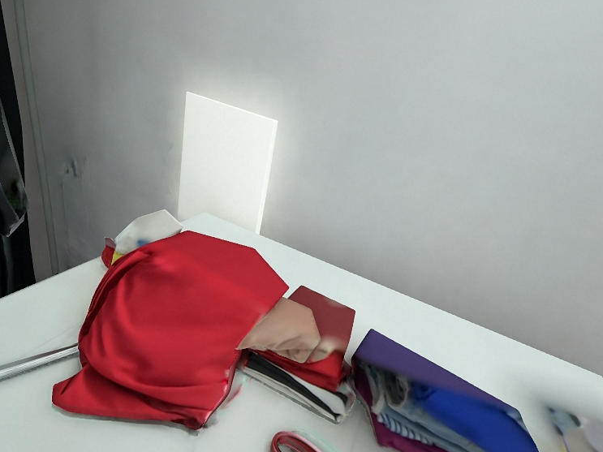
The red folded cloth at <200, 282> appears at a camera distance of 452 mm.
The depth of the beige cloth at <272, 336> is 436 mm.
The depth at pixel <499, 431> is 387 mm.
